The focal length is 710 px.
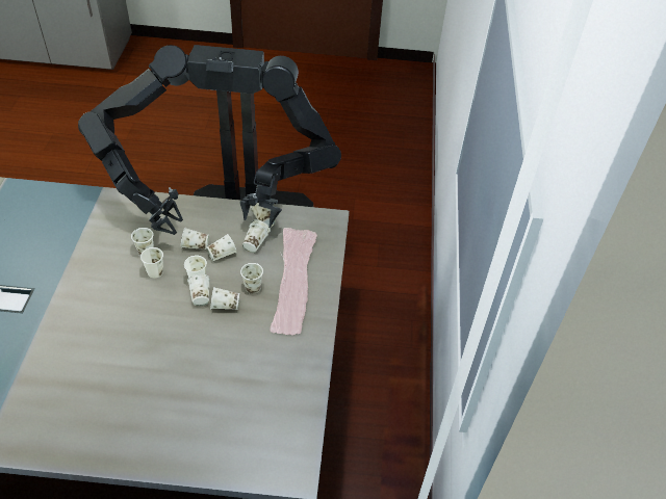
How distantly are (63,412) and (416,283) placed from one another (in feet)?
6.18

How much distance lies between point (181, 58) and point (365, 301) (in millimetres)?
1484

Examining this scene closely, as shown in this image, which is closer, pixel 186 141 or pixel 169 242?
pixel 169 242

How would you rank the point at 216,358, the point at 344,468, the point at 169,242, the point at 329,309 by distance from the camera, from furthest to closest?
the point at 344,468 > the point at 169,242 > the point at 329,309 > the point at 216,358

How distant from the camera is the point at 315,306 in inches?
99.25

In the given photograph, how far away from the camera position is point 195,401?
2248 mm

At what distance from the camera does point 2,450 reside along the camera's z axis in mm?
2115

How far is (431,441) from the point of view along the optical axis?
2.94 metres

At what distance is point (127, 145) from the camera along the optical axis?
4.20 meters

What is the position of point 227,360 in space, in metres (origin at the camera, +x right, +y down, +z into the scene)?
(-0.348, 0.366, 2.356)

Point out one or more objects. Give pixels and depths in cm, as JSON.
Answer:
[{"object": "silver rectangle", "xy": [10, 289], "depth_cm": 251.7}, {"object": "pink wrinkled strip", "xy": [289, 286], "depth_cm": 256.7}, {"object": "cream patterned paper cup", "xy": [225, 298], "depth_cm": 245.1}]

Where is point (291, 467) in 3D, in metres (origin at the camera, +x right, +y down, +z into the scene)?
(-0.122, 0.647, 2.113)

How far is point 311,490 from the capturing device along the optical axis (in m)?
2.07

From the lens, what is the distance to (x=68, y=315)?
2.45 meters

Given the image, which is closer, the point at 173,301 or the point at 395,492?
the point at 173,301

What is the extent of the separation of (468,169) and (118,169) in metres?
1.27

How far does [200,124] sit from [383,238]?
1414 mm

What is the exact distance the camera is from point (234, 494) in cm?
207.3
